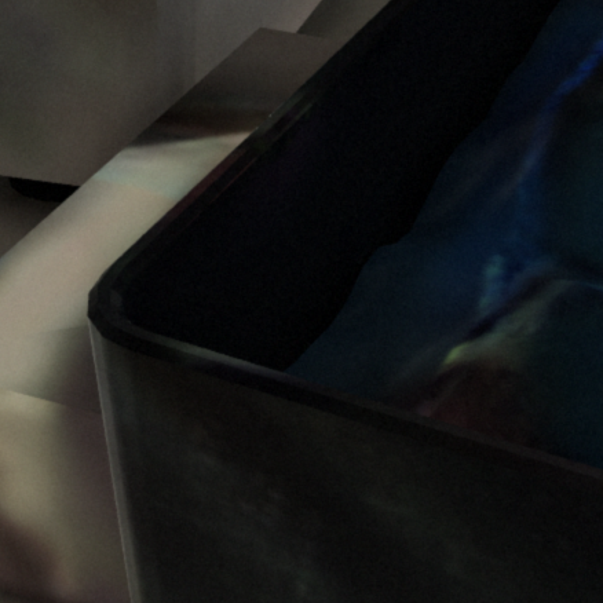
The z-distance from the camera to point (511, 110) is 0.25 metres.
Given point (490, 249) and point (197, 442), the farther one from the lens is point (490, 249).
Measured from the camera, point (125, 468) is 0.20 metres away.
The range from the camera to point (254, 218) is 0.22 metres.
The depth of point (567, 471) is 0.17 metres.
